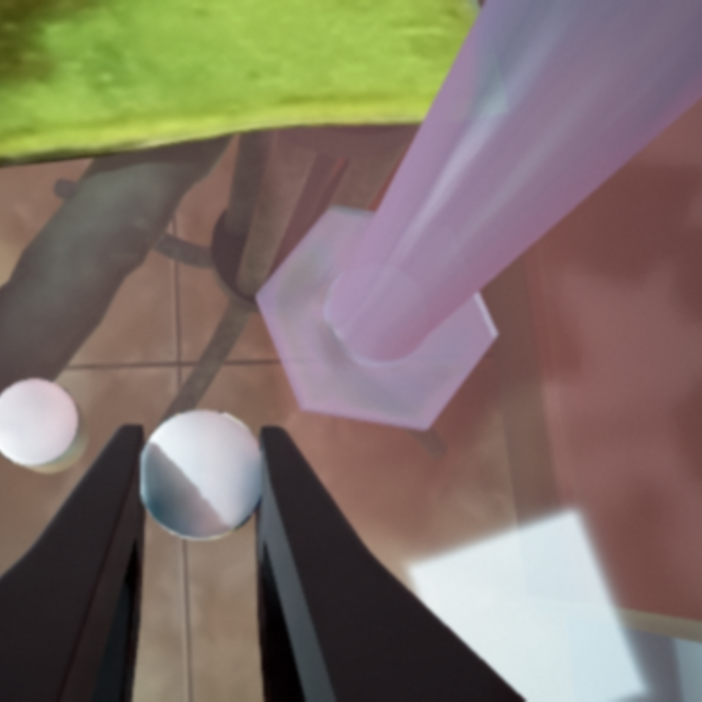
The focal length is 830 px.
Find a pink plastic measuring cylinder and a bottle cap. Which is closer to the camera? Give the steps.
Pink plastic measuring cylinder: at (369, 320), depth ≈ 15.4 cm
Bottle cap: at (215, 490), depth ≈ 10.5 cm
Depths: 10.5 < 15.4
Closer to the camera: bottle cap
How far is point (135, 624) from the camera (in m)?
0.103
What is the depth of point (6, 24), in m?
0.192
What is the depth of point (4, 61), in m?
0.190
